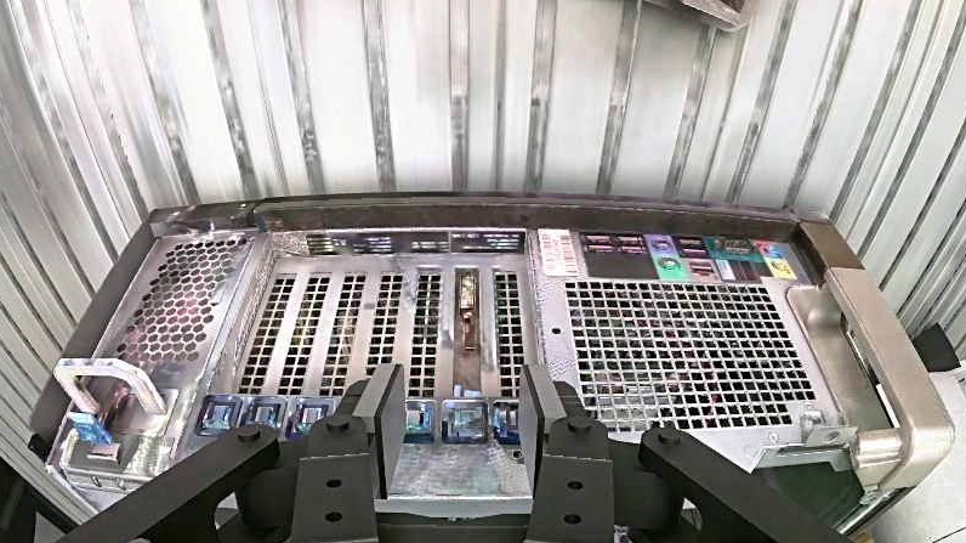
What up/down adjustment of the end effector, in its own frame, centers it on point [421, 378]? Shift 29 millimetres down.
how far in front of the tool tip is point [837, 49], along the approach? Still 125 millimetres.
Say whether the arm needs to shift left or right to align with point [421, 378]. Left, as far as I can tell.
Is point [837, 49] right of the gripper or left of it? Right for point [837, 49].
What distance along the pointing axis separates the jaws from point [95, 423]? It's 20 millimetres.
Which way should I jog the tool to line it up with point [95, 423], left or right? Left.
